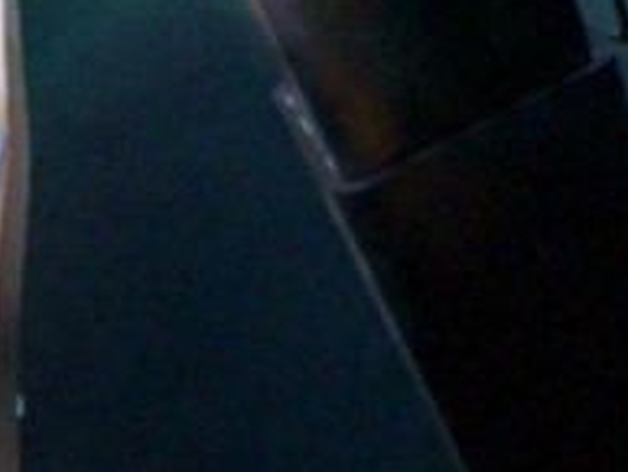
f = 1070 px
Query: In this photo, does the spot at pixel column 226, row 444 lie less than 0.93 meters from the point the shot was taken from? Format: JSON
Result: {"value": false}
Query: Say the depth of the spot at pixel column 545, row 190. [m] Roughly is fine. Format: JSON
Result: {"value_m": 0.6}
Query: Camera distance of the spot at pixel column 34, row 346 in m? Roughly is fine. Format: JSON
Result: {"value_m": 2.0}
Query: From this vantage point, how far off is the spot at pixel column 300, row 372 in m? Roughly is fine. Format: JSON
Result: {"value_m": 1.6}
Query: Which object lies further away from the lens, the spot at pixel column 512, row 216 or the spot at pixel column 310, row 265? Format: JSON
Result: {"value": "spot at pixel column 310, row 265"}
Query: What is the distance between the camera and the spot at pixel column 473, row 157 in m? Roughly is fine. Format: JSON
Result: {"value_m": 0.6}
